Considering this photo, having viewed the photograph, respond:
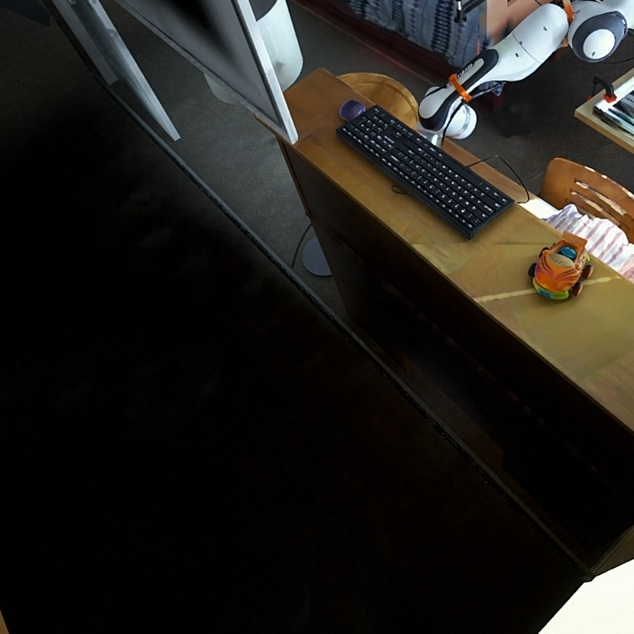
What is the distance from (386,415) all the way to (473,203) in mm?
1218

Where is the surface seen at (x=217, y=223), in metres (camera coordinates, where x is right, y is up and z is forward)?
(-0.498, 0.474, 2.878)

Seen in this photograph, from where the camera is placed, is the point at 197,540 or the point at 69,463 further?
the point at 69,463

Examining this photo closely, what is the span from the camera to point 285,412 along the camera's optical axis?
2310 mm

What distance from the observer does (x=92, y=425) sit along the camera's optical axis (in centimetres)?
249.3

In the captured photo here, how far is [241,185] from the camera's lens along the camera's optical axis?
9.723 ft

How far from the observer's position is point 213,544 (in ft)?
7.014

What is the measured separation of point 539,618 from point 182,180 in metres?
2.542

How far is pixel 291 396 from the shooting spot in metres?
2.336

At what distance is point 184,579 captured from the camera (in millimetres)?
2105

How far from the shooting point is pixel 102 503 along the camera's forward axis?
231.7cm

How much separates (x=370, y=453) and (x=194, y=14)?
1563mm

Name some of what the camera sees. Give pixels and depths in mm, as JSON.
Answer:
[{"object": "black keyboard", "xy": [386, 136], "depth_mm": 1299}, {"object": "orange toy car", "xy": [564, 255], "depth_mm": 1024}]

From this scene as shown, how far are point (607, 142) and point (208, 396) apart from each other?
7.013 ft

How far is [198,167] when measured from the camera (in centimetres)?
310.3

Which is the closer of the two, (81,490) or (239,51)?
(239,51)

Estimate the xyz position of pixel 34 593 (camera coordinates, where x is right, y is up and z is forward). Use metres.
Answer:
(-1.026, -1.002, 2.217)

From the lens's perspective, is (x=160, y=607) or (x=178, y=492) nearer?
(x=160, y=607)
